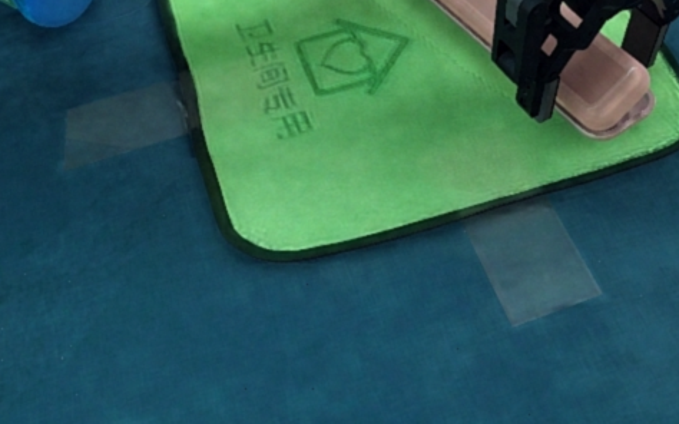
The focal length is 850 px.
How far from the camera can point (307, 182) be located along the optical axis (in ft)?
1.691

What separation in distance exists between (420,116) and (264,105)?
102 mm

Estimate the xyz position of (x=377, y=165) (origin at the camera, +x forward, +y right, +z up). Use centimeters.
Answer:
(51.7, 2.3, 2.8)

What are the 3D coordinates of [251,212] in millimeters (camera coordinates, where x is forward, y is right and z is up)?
(507, -53, 0)

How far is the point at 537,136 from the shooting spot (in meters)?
0.517

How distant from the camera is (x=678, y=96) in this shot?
524 millimetres

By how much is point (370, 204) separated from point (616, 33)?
20.4cm

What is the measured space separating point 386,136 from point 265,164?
7.7 cm

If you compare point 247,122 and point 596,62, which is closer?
point 596,62

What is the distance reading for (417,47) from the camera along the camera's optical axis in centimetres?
56.9

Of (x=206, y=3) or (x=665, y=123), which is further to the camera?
(x=206, y=3)

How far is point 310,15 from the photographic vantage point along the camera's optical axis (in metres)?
0.597

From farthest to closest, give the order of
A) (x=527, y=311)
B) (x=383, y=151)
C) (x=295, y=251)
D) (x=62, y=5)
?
(x=62, y=5), (x=383, y=151), (x=295, y=251), (x=527, y=311)

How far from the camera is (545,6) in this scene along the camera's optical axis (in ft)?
1.364

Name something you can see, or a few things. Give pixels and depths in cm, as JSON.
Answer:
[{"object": "clear tape", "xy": [527, 267], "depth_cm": 47.3}]

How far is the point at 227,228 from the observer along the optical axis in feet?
1.640

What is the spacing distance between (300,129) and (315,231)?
0.257ft

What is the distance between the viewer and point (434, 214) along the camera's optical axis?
0.494m
